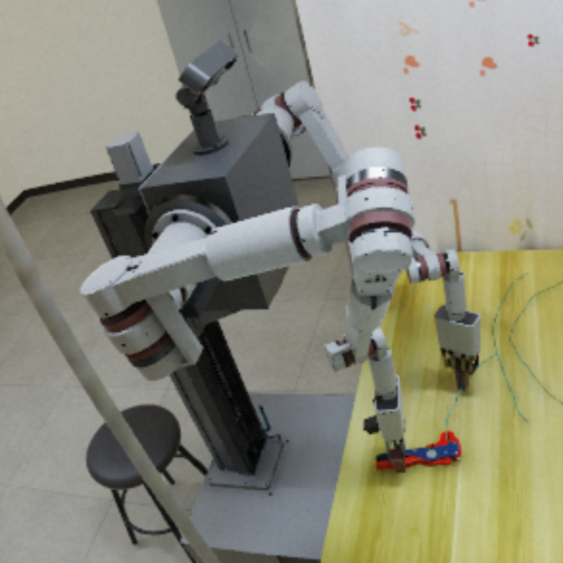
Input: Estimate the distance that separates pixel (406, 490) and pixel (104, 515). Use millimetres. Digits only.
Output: 1498
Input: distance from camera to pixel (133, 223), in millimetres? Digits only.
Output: 1183
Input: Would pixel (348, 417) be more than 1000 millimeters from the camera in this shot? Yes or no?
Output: Yes.
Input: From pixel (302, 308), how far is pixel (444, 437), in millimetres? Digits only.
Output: 1771
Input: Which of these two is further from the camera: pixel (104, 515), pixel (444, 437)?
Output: pixel (104, 515)
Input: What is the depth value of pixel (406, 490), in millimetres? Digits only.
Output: 1114
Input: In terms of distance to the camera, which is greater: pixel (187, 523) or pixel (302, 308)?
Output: pixel (302, 308)
